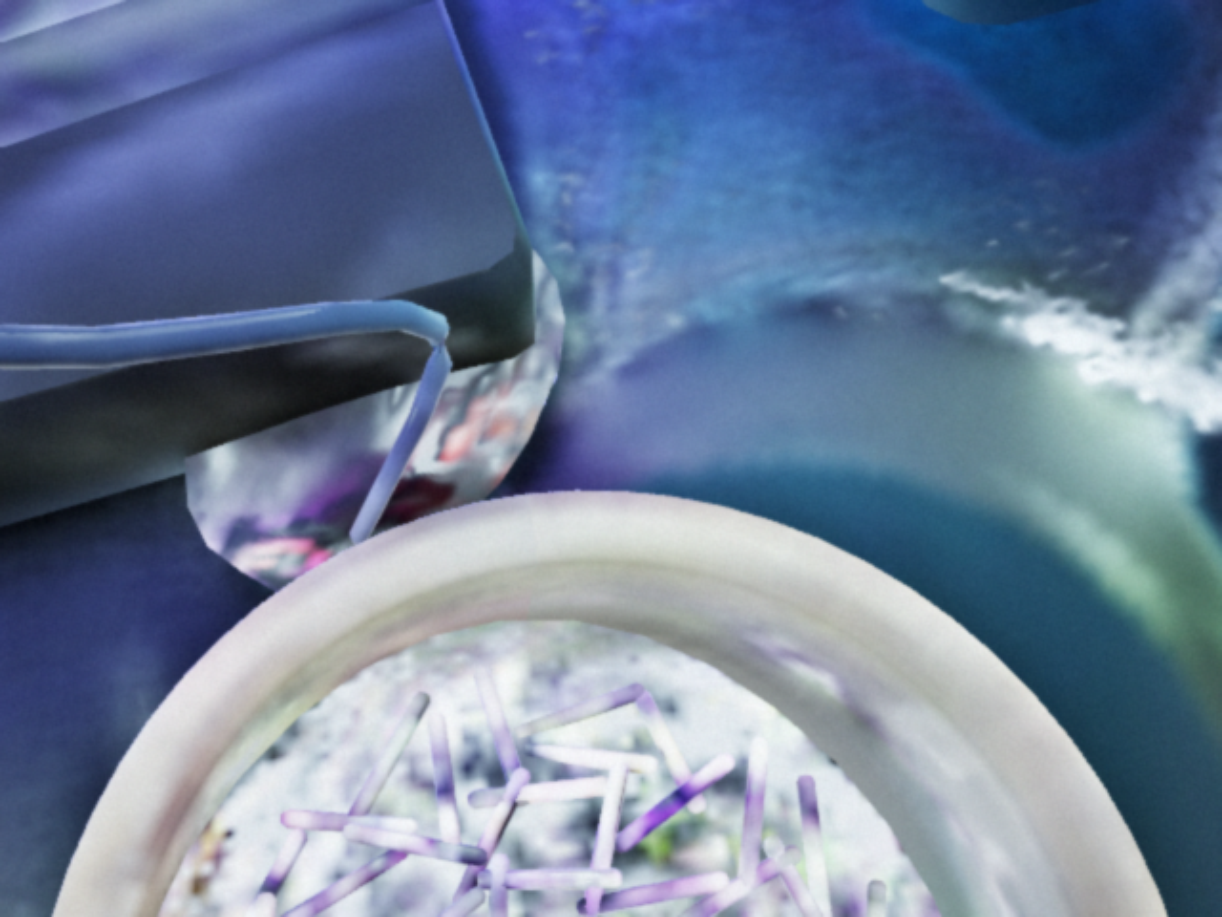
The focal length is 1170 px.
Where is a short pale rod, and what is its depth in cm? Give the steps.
Pixel: (562, 875)
Endpoints: (504, 879), (621, 879)
Span in the image = 621 - 504 = 117 px
Actual span ≈ 1.0 cm
Depth = focal length * actual span / span in the image = 1170 * 1.0 / 117 = 10.0 cm
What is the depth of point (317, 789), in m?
0.108
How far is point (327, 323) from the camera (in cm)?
7.7
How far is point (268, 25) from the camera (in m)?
0.067
